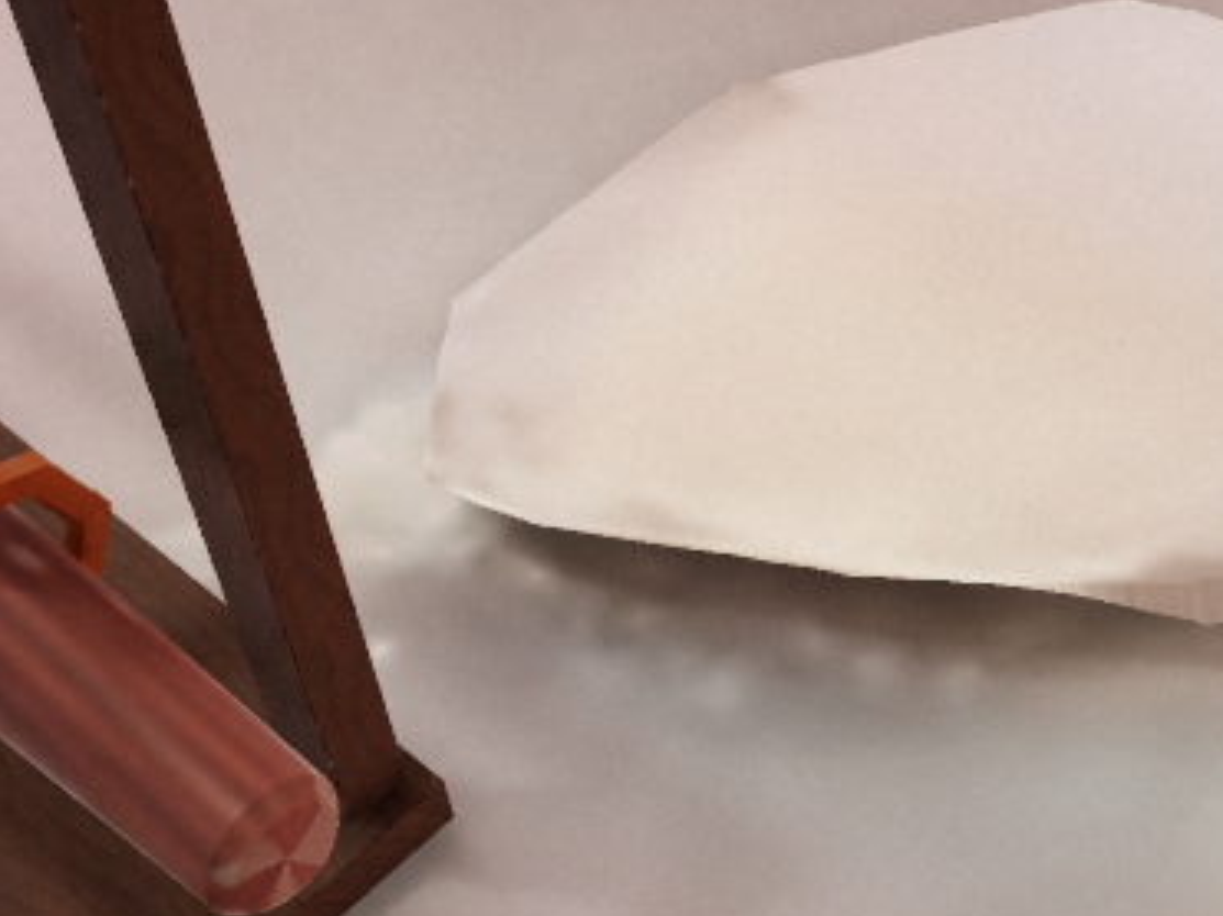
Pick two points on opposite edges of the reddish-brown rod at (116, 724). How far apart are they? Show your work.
Physical size ≈ 3.0 cm
Edge pixels: (63, 788), (179, 649)
Size in pixels = √((179 - 63)² + (788 - 649)²) = 181 px
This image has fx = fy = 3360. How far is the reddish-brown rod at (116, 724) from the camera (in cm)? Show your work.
Distance = focal length × physical size / size in pixels = 3360 × 3.0 / 181 = 55.7 cm
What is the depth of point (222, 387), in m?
0.583
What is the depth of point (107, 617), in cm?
56.4
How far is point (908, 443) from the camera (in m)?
0.726
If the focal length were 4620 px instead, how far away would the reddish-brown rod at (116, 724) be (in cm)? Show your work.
Distance = focal length × physical size / size in pixels = 4620 × 3.0 / 181 = 76.6 cm
